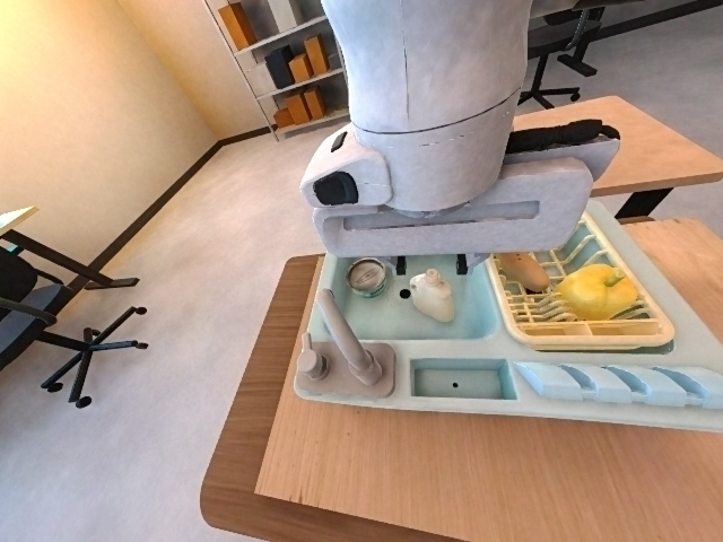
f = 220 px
**Question:** What's the range from the camera to the white cleaner bottle at (427, 287) (millimetres)? Digits only.
**Answer:** 262

**Question:** The yellow bell pepper at (601, 302) or the yellow dish rack at (526, 331), which one's closer?
**Answer:** yellow bell pepper

**Question:** Depth of point (623, 116) from the viewer (millimetres)? Digits only.
**Answer:** 536

**Question:** camera to point (479, 8) distance pls
I need it in millimetres. Digits only.
**Answer:** 72

**Question:** Figure out whether point (447, 382) or point (451, 51) is nearer the camera.
**Answer:** point (451, 51)

**Question:** I'd like the distance from the camera to point (354, 36). I need it in millimetres. Digits only.
**Answer:** 86

**Question:** Depth estimate for point (362, 141), please. I need it in millimetres. Digits only.
**Answer:** 123

